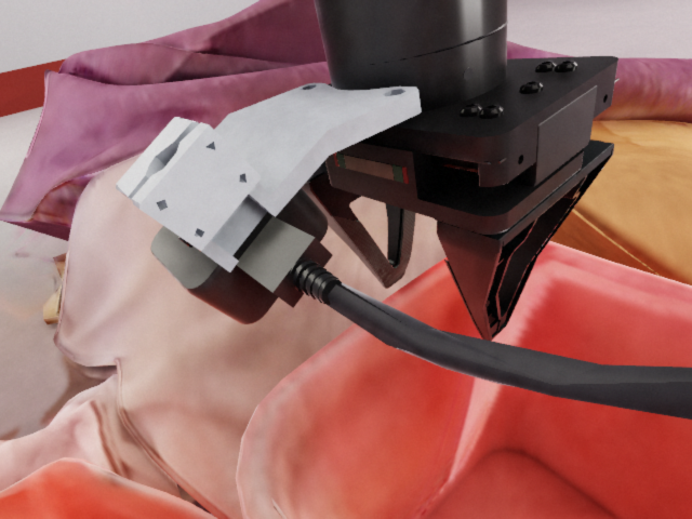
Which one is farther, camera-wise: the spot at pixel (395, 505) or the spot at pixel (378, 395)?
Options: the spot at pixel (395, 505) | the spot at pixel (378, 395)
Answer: the spot at pixel (395, 505)
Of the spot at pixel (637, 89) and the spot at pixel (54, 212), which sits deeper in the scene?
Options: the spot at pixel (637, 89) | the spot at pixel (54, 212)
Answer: the spot at pixel (54, 212)
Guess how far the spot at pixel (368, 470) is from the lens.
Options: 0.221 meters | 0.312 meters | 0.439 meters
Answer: 0.221 meters
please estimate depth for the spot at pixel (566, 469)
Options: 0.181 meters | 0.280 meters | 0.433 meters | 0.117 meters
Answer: 0.280 meters
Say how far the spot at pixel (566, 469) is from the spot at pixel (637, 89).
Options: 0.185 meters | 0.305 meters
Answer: 0.305 meters
